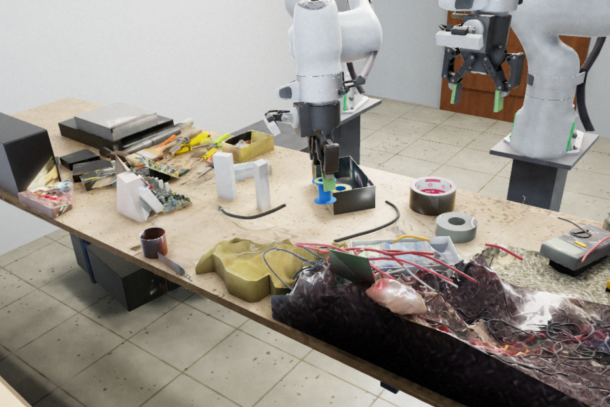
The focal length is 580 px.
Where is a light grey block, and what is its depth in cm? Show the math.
Position in the image: (225, 172)
Edges: (222, 152), (227, 199)
Size in pixels = √((227 − 222)² + (199 − 152)²) = 47 px
Actual size ≈ 11.3 cm
Depth = focal length × actual size / size in pixels = 580 × 11.3 / 47 = 139.4 cm
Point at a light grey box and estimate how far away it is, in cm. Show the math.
Position in the image: (116, 117)
Edges: (85, 131), (149, 110)
Size in pixels = √((149 − 85)² + (131 − 110)²) = 67 px
Actual size ≈ 20.1 cm
Depth = focal length × actual size / size in pixels = 580 × 20.1 / 67 = 174.0 cm
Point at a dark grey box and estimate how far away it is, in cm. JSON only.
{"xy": [5, 146], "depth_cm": 138.1}
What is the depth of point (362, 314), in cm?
84.2
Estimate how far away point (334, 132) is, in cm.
188.0
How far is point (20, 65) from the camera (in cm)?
260.0
